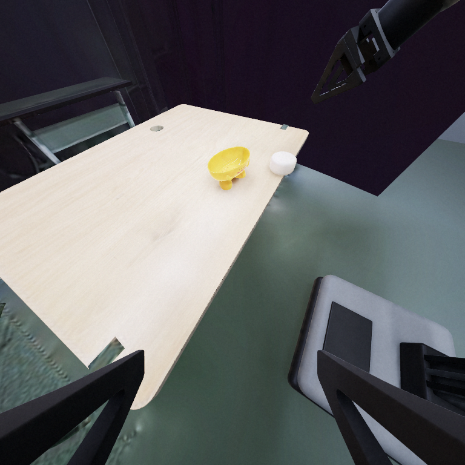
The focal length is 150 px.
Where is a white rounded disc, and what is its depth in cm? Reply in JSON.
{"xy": [286, 167], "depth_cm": 38.9}
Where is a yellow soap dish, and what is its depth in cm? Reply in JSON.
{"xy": [227, 164], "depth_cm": 40.3}
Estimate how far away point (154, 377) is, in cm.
19.0
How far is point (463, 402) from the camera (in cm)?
37.8
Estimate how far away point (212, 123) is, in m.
0.600
